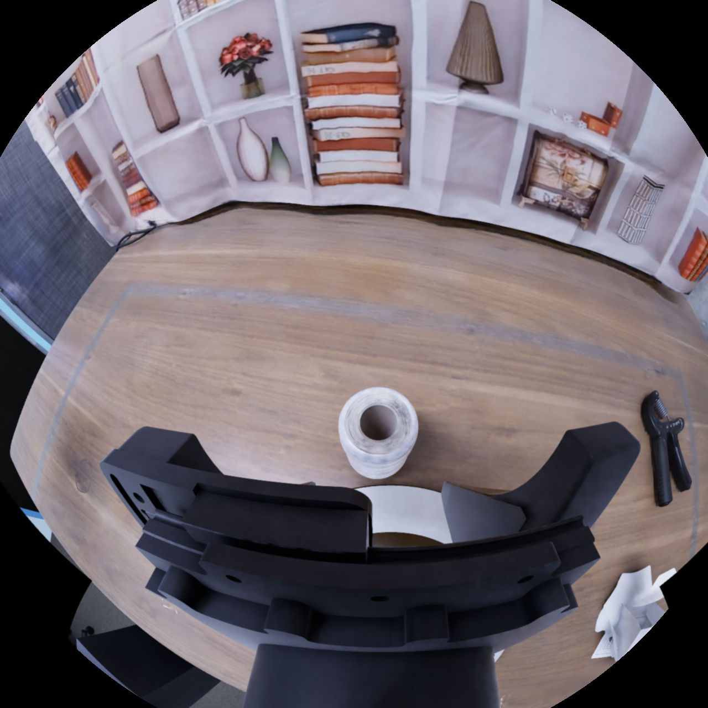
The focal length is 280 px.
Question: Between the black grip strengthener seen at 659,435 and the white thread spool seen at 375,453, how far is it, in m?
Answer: About 0.380 m, straight-line.

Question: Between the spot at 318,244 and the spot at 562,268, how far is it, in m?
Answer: About 0.408 m, straight-line.

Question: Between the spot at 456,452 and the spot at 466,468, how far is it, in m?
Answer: About 0.019 m, straight-line.

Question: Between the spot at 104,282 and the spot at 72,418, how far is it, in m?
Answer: About 0.339 m, straight-line.

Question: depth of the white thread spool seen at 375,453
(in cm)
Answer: It's roughly 15.1 cm from the lens.

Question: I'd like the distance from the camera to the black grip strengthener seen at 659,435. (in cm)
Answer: Somewhere near 18.8 cm.

